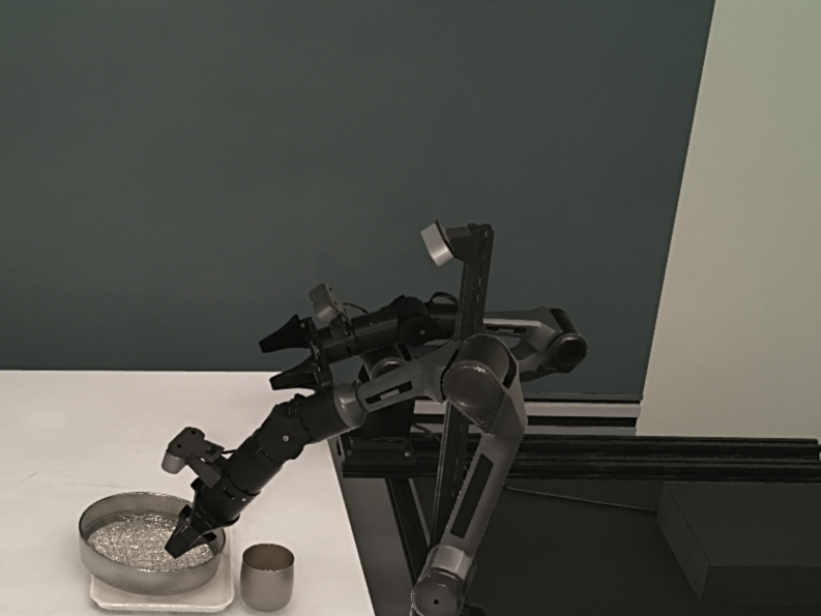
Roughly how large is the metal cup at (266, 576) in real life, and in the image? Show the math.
Real size ≈ 9.5 cm
Edge pixels: (266, 543), (266, 612)
Size in the image = 612 − 543 = 69 px
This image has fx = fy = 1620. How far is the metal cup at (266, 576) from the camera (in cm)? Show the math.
Distance = focal length × real size ÷ size in the image = 1620 × 9.5 ÷ 69 = 223.0 cm
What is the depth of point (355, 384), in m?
1.898
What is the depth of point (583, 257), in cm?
291.4
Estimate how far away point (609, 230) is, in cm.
289.4
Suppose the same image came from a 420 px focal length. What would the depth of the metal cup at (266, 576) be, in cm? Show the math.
Distance = focal length × real size ÷ size in the image = 420 × 9.5 ÷ 69 = 57.8 cm
